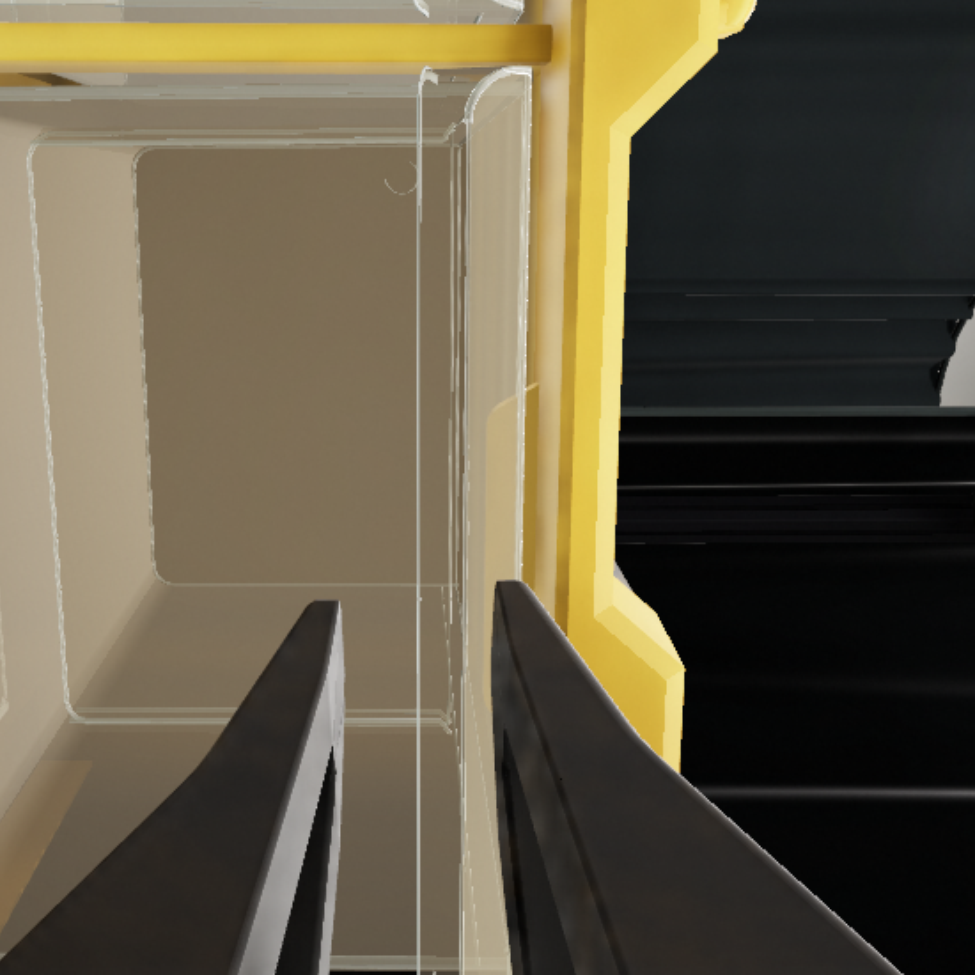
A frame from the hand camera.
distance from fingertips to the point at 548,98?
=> 6.0 cm
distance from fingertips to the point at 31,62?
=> 7.5 cm
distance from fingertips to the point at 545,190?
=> 5.1 cm
